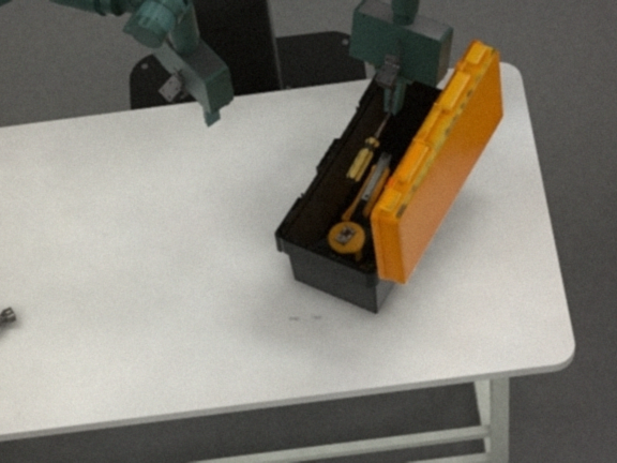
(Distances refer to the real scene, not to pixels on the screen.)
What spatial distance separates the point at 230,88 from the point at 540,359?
640mm

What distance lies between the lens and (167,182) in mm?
3294

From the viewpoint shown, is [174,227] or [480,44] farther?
[174,227]

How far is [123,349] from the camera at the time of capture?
3.127 metres

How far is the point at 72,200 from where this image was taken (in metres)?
3.290

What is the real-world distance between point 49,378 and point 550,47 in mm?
1657

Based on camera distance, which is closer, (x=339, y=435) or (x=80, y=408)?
(x=80, y=408)

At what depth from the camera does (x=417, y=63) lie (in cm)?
302.0

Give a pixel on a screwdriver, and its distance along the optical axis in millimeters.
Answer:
(355,168), 3072 millimeters

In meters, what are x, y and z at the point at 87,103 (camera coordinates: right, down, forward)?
(-0.487, -0.282, 4.345)

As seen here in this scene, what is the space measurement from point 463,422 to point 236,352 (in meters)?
0.865

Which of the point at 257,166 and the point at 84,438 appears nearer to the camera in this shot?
the point at 257,166

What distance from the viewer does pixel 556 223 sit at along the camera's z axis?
13.368ft

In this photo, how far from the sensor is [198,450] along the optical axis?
3860mm

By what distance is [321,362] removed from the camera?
308.5cm

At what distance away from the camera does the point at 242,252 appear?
3.208m

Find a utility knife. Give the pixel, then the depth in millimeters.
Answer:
(376, 183), 3227 millimeters

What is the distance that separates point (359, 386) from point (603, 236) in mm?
1144

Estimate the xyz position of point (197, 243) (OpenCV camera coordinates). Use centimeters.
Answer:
(-18.1, 2.0, 322.4)
